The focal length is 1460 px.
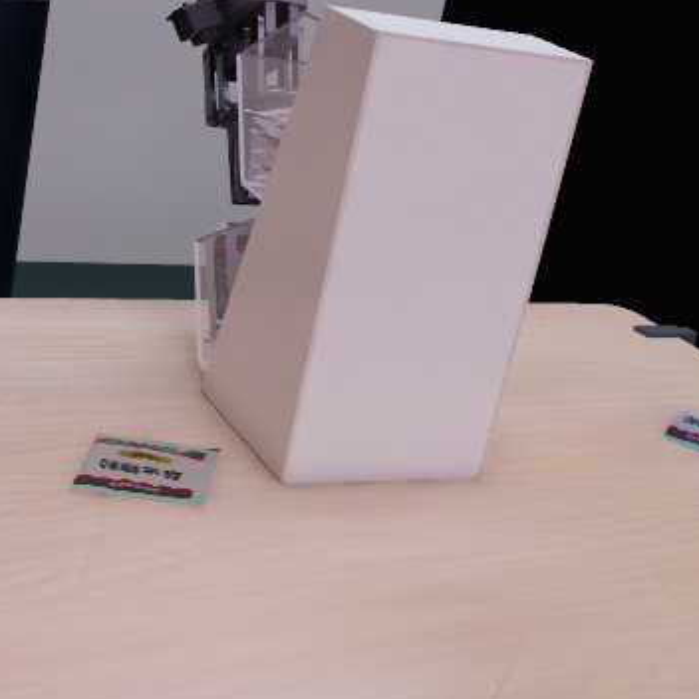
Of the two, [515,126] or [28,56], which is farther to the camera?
[28,56]

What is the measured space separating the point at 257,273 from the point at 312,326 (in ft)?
0.25

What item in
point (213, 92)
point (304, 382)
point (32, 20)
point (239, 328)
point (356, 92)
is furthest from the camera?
point (32, 20)

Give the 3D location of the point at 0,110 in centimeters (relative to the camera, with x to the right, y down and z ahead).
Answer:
(-36.3, -24.9, 153.0)

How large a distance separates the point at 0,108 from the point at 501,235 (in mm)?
864

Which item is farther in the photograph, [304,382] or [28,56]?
[28,56]

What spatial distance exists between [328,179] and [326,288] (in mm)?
57

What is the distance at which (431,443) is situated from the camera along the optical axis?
85.2 cm

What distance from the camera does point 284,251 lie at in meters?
0.81

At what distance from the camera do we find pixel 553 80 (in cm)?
78.7

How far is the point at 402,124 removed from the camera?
2.480ft

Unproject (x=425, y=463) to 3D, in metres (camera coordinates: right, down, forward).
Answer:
(0.045, 0.067, 0.856)

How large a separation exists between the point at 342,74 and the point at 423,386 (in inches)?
7.25

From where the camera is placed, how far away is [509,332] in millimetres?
844

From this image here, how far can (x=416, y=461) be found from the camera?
85.2cm

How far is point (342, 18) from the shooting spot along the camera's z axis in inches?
29.88

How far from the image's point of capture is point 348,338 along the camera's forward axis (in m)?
0.80
